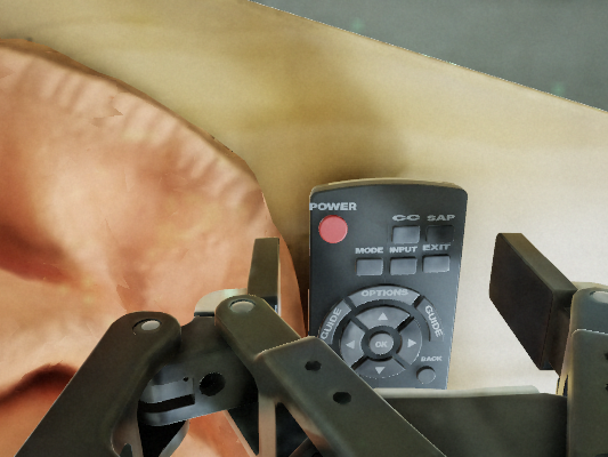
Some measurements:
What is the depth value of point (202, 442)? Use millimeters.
about 168 millimetres
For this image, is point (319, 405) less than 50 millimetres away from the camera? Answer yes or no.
no
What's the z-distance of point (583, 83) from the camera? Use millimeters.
about 410 millimetres
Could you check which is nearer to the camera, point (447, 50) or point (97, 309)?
point (97, 309)
